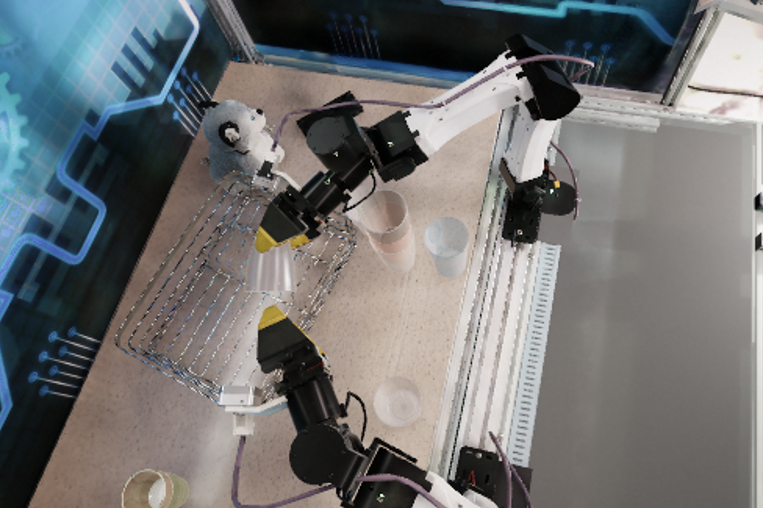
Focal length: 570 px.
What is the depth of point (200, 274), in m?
1.16
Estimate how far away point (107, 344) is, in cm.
114.7
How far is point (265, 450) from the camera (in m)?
1.04
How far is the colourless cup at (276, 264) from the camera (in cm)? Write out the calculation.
Actual size: about 6.5 cm
Edges: (247, 264), (293, 264)
Apparent size = 293 - 247 = 46 px
Distance from the camera = focal length * actual size / apparent size = 570 * 6.5 / 46 = 80.5 cm
